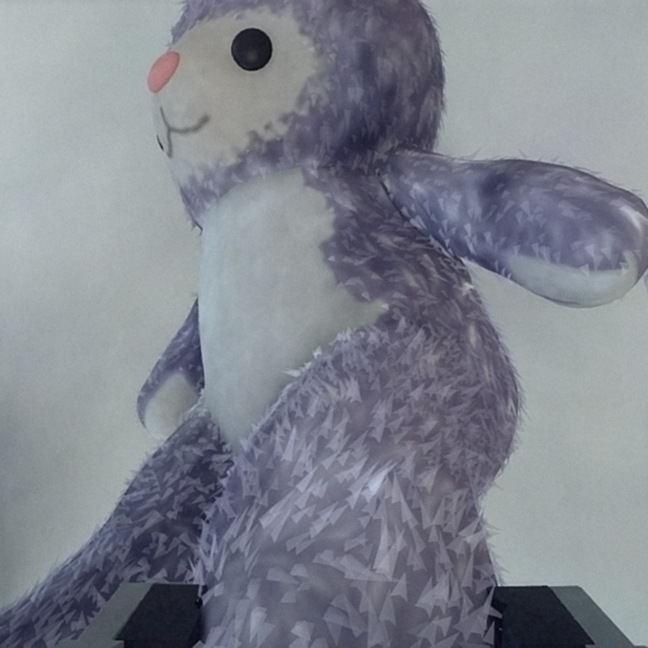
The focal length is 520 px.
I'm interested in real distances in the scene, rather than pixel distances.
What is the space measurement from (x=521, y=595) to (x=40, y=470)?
314 mm

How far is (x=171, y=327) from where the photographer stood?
0.316m

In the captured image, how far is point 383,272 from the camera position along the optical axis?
0.149 m

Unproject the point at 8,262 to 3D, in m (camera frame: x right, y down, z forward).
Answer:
(-0.195, -0.038, 0.320)

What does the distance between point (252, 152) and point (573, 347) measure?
0.769 ft

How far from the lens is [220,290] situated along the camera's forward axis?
161mm

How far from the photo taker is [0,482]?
313mm

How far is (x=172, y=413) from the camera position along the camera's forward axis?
0.703ft

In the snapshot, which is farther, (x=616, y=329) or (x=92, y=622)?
(x=616, y=329)

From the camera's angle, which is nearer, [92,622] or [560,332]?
[92,622]

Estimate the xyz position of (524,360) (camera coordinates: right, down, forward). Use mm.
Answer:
(119, 22, 309)

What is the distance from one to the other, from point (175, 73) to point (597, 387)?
0.279 meters

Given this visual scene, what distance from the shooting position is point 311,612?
0.213 ft

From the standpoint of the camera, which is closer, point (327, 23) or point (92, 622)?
point (92, 622)

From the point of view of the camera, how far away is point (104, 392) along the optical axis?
31.5 centimetres

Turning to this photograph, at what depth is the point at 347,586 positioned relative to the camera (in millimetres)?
68

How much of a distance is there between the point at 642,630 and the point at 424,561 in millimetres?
316
